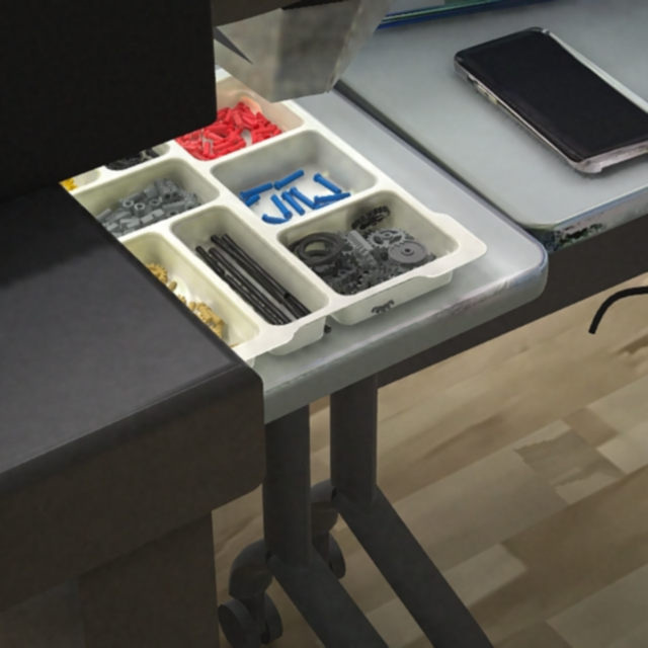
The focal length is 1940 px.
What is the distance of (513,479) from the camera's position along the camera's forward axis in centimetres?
196.0

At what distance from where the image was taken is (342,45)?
799 millimetres

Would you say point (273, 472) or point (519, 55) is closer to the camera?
point (519, 55)

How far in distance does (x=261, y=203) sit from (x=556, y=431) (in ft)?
2.729

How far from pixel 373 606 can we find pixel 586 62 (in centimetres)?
65.7

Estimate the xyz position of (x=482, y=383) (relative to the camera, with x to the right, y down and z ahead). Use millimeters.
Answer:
(170, 63, 2076)

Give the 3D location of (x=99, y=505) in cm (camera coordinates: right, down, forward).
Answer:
(-5.4, 4.4, 46.5)

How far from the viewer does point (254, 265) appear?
118.6 cm

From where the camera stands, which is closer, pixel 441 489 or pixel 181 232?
pixel 181 232

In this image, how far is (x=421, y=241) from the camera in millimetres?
1210

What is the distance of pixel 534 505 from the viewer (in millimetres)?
1931

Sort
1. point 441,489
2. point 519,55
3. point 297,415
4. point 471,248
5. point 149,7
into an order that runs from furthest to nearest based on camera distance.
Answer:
point 441,489 > point 297,415 > point 519,55 > point 471,248 > point 149,7

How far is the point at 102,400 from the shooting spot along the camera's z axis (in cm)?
46.4

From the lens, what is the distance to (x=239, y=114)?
1.323 metres

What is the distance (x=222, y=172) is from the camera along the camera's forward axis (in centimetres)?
125.0

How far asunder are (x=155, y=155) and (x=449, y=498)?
76.0 centimetres

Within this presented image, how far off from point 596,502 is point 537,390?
177 mm
